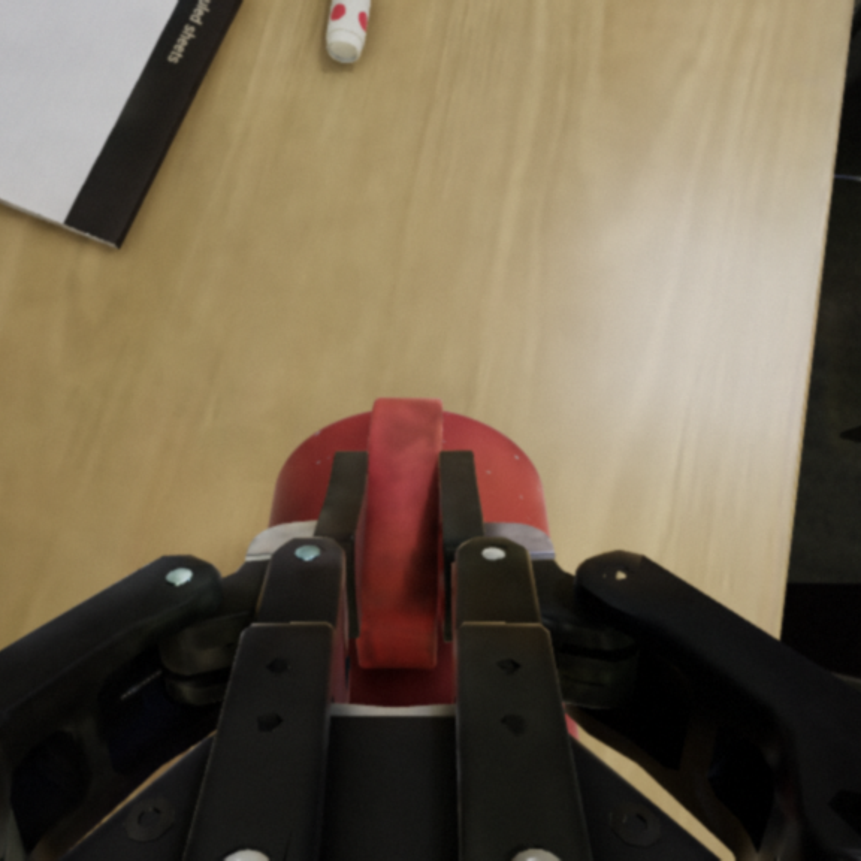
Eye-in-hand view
**Question:** Give me the in-plane correction for aiming the gripper at the white marker.
**Answer:** 2.8cm to the left, 10.9cm up

**Question:** Compute the distance along the gripper's forward axis from the finger tips to the white marker.
**Answer:** 22.7cm

